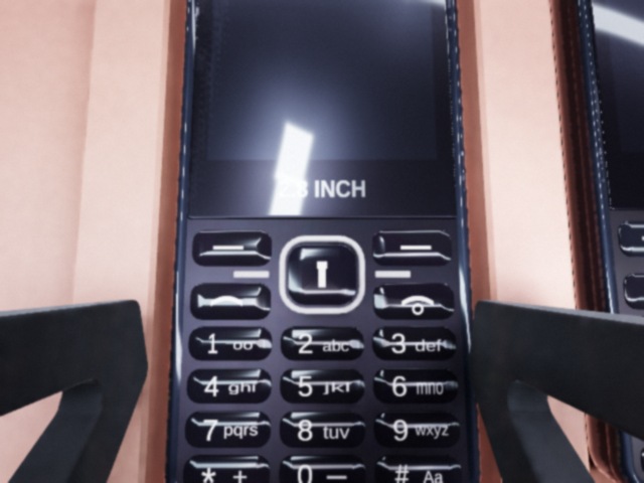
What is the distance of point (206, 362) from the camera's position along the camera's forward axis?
0.07 metres

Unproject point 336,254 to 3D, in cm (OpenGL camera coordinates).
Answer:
(0.3, -0.2, -7.6)

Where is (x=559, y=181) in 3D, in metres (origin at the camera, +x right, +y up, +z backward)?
(0.045, 0.011, -0.079)

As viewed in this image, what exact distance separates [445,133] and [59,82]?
0.276ft

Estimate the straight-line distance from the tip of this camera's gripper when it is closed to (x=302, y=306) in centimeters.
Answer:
0.6

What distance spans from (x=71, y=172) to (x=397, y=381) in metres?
0.08

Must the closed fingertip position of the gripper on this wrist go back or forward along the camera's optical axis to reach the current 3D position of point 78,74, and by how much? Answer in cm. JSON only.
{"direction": "forward", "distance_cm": 2.1}

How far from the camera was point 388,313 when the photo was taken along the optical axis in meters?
0.07

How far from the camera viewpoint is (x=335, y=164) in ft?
0.26

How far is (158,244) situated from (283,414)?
0.04 meters

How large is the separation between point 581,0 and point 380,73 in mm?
43

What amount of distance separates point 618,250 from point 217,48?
85 mm

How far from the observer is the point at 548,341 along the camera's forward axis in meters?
0.05

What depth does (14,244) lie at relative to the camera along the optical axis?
0.290ft

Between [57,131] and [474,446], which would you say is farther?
[57,131]

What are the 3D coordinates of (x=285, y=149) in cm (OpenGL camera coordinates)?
(-0.7, 1.7, -7.9)

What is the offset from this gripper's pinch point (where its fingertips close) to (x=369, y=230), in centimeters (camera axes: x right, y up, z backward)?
(1.1, 1.8, -0.5)

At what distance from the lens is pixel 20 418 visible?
0.08 m

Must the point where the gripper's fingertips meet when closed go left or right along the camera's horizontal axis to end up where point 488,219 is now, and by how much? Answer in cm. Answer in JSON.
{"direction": "right", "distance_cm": 3.4}

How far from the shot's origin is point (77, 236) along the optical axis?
78 millimetres

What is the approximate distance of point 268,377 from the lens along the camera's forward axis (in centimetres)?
7.3

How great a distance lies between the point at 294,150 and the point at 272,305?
0.096 ft

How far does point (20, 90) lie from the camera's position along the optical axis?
0.305ft
